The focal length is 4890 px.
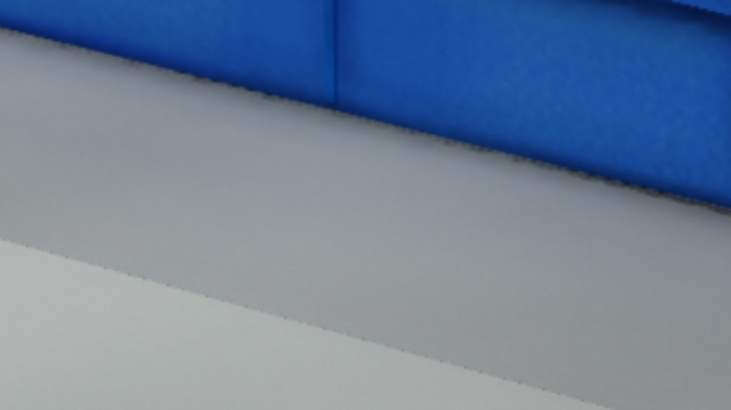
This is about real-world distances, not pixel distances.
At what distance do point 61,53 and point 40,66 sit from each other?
19 mm

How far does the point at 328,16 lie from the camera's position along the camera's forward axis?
1240mm

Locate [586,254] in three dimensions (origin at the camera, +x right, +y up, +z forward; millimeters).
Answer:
(52, -12, 1146)

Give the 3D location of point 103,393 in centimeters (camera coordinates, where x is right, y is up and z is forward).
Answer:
(-5.4, -3.9, 100.1)

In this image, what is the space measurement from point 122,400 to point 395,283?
0.404 feet

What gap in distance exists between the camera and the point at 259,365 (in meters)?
1.034

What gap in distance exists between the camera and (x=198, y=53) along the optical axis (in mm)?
1270

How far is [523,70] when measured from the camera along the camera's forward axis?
1215mm

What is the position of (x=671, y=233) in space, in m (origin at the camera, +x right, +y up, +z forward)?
(0.073, -0.007, 1.174)

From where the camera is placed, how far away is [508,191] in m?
1.195

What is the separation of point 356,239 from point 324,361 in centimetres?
9.8

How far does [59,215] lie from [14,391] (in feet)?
0.461

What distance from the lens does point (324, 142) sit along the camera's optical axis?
1223 millimetres

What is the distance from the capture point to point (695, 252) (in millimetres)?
1158

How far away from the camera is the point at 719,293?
112.5 centimetres

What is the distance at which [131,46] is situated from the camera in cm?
128.2
